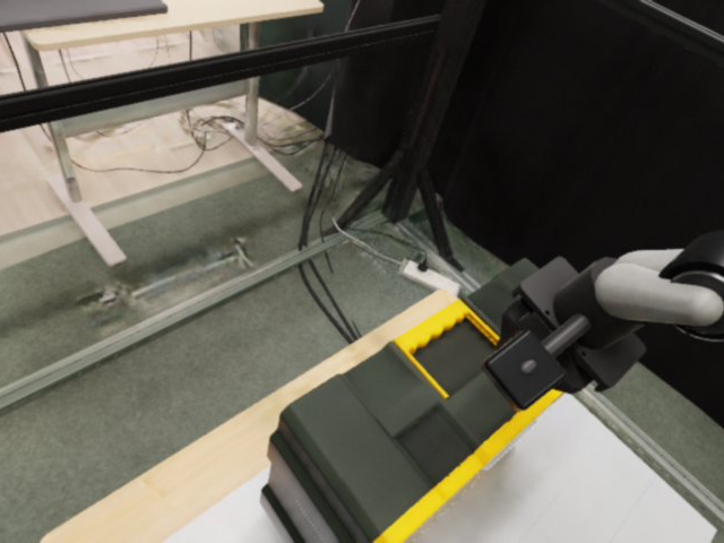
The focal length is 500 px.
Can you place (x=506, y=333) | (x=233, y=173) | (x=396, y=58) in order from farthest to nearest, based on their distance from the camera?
(x=233, y=173) → (x=396, y=58) → (x=506, y=333)

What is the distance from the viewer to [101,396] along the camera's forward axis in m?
1.370

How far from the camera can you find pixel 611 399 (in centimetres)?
171.5

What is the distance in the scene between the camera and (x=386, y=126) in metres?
2.113

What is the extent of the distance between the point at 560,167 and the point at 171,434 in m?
1.439

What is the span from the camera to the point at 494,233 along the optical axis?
1.992 m

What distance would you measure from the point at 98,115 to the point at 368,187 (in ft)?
3.111

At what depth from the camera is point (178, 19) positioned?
1331 millimetres

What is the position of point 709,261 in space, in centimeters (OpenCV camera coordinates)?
(20.4, -0.6, 29.4)

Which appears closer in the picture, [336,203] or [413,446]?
[413,446]

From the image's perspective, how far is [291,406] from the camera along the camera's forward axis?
17.98 inches

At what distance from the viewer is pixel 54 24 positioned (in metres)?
1.181

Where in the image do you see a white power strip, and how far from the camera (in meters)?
(422, 279), 1.865 meters

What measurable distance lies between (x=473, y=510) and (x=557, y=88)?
51.47 inches

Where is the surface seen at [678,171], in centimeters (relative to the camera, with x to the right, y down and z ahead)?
(90.3, -28.6, 143.1)

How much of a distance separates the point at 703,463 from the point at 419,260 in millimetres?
1155

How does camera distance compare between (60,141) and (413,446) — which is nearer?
(413,446)

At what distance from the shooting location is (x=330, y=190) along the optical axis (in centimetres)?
213.9
